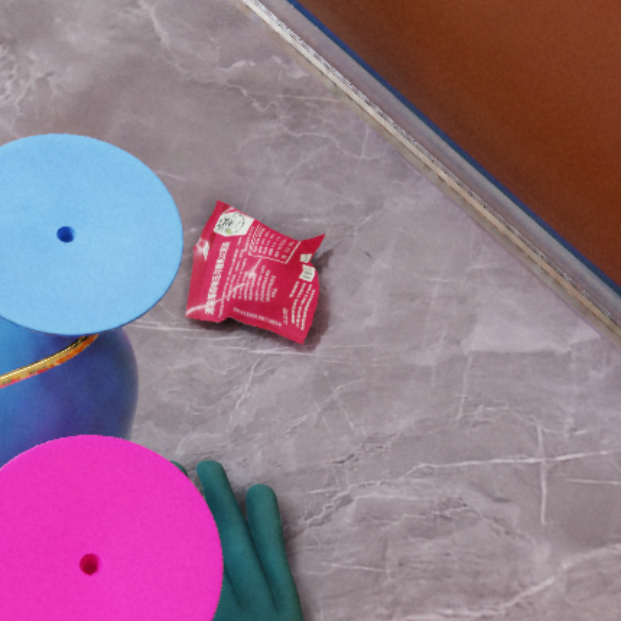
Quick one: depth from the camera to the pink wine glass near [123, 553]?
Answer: The pink wine glass near [123, 553] has a depth from the camera of 338 millimeters.
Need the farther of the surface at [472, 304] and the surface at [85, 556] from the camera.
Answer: For the surface at [472, 304] versus the surface at [85, 556], the deeper object is the surface at [472, 304].
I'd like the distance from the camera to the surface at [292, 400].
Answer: The camera's distance to the surface at [292, 400] comes out to 744 millimeters.
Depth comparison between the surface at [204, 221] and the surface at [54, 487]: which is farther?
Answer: Comparing the surface at [204, 221] with the surface at [54, 487], the object at greater depth is the surface at [204, 221].
